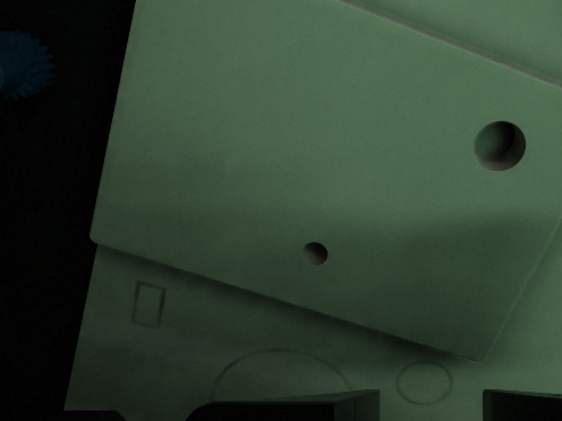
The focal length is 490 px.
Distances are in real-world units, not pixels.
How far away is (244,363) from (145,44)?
0.434 feet

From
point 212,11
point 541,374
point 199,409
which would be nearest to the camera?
point 199,409

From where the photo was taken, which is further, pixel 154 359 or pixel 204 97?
pixel 154 359

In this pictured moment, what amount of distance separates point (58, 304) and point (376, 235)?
14.0 centimetres

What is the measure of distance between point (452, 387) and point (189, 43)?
6.64 inches

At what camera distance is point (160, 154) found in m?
0.171

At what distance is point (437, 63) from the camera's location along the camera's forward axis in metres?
0.140

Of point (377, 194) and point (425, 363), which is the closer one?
point (377, 194)

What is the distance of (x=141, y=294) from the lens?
8.43 inches

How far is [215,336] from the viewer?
216 mm

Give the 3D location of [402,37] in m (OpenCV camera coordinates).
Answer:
(0.036, -0.052, 0.140)

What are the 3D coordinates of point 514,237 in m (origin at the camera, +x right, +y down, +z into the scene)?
(0.080, 0.010, 0.158)

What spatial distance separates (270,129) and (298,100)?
14 mm

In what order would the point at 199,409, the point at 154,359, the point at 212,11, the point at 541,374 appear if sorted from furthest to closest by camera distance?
the point at 154,359 > the point at 541,374 > the point at 212,11 > the point at 199,409

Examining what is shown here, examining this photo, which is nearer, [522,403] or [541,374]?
[522,403]

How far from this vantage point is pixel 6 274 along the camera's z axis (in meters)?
0.230

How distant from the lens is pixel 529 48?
14.5cm

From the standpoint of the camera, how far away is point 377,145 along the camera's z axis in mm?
155

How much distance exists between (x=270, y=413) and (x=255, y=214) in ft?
0.277

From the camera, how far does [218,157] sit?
0.168 m

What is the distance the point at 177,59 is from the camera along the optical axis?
0.157 metres

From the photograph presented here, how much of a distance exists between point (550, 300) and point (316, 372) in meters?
0.100

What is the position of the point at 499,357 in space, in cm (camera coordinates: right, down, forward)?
(9.0, 6.1, 19.6)
